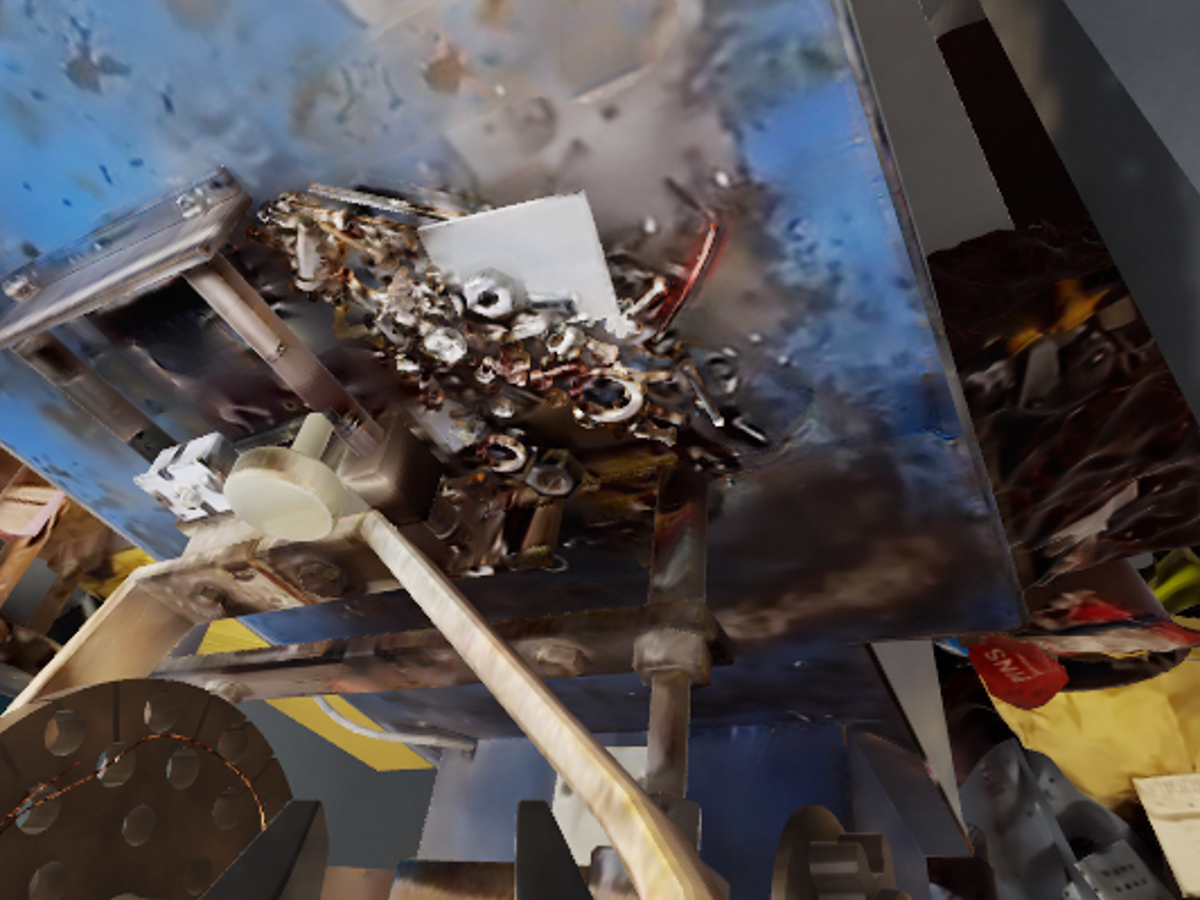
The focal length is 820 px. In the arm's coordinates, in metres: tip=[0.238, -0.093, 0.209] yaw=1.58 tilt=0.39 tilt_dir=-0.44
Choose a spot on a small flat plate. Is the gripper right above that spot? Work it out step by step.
Small flat plate: pixel (562, 274)
Spot straight below the gripper: (570, 216)
Error right in the picture ≈ -0.002 m
Error up in the picture ≈ -0.019 m
Picture right, in the arm's axes = (cos(yaw), sin(yaw)) = (cos(1.58), sin(1.58)) = (-0.009, 1.000)
Picture up, in the arm's axes = (-sin(yaw), cos(yaw)) = (-1.000, -0.009)
Move = error right × picture right + error up × picture up = -0.002 × (-0.009, 1.000) + (-0.019) × (-1.000, -0.009) = (0.019, -0.002) m
New position = tip + move = (0.238, -0.093) + (0.019, -0.002) = (0.257, -0.095) m
Length of the move = √(0.019² + (-0.002)²) = 0.019 m
Lined up (within 0.02 m)? 0.019 < 0.02, so yes
